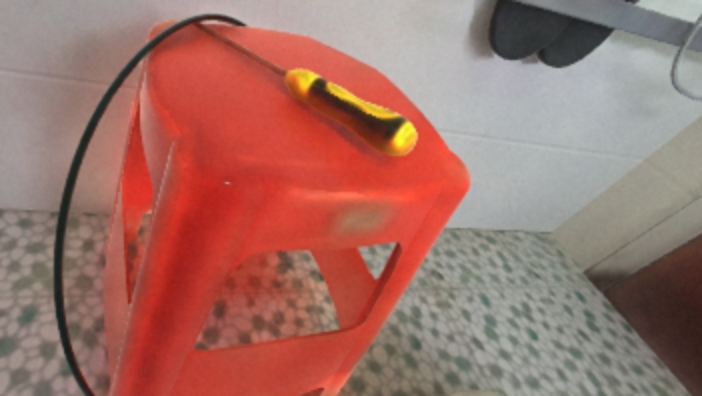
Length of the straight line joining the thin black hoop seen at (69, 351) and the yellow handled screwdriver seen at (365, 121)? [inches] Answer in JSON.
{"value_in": 11.6}
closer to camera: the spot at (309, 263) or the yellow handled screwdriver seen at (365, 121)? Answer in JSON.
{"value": "yellow handled screwdriver seen at (365, 121)"}
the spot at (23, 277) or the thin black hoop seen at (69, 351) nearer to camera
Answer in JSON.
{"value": "thin black hoop seen at (69, 351)"}
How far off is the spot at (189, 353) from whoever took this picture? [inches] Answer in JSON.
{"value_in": 12.5}
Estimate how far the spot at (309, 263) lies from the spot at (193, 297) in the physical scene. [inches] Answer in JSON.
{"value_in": 20.7}
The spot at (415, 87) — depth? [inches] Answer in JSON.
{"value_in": 27.7}
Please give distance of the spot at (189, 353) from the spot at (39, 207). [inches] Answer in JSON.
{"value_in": 19.8}
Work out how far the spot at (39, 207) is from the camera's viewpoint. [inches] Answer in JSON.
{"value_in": 21.9}
